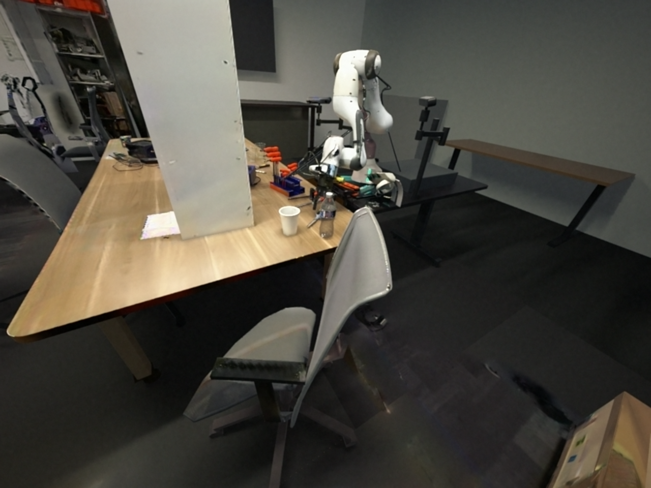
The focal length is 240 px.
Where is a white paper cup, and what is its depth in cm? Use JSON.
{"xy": [291, 222], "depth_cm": 101.8}
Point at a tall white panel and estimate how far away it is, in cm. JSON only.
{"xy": [193, 54], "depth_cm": 71.5}
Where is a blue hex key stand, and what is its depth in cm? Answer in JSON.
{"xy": [295, 185], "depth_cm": 146.5}
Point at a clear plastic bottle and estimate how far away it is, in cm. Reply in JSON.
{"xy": [329, 217], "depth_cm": 99.5}
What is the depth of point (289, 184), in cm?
142.6
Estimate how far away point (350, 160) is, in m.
1.122
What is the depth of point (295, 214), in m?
1.002
